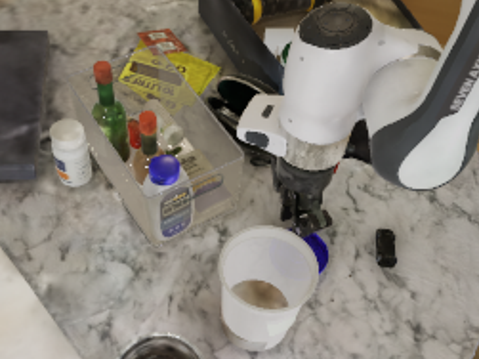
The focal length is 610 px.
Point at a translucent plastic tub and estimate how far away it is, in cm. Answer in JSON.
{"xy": [254, 256], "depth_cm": 77.7}
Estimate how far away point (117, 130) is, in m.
0.876
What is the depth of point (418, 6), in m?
2.405
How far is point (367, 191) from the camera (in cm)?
95.4
